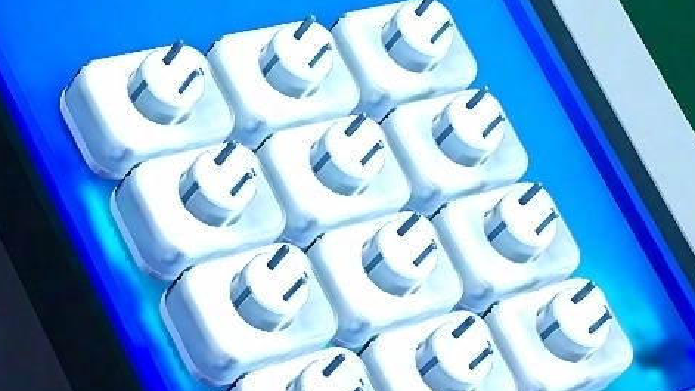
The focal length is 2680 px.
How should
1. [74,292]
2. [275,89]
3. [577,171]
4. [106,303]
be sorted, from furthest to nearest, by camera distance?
[74,292], [577,171], [275,89], [106,303]

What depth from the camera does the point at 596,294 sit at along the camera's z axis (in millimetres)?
1466

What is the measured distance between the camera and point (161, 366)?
4.404 ft

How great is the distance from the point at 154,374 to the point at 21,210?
3.286 ft

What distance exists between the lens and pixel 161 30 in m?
1.459

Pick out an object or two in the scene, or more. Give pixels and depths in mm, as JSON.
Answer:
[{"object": "white plug adapter", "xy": [136, 118], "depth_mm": 1378}]

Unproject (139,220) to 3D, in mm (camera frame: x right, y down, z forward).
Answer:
(-105, 13, 1356)

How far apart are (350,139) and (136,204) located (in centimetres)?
12.8

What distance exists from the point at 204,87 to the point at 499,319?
0.656ft

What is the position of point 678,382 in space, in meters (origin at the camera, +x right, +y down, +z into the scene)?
(0.185, 0.105, 1.503)

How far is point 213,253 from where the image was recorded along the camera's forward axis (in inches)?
53.62

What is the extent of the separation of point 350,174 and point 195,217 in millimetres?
92

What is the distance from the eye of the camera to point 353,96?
1458 mm

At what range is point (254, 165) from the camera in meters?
1.399

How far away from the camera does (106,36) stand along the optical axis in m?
1.438

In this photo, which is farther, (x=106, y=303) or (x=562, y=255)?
(x=562, y=255)

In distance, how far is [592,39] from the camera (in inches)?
63.84

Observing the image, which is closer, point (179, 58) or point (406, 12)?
point (179, 58)
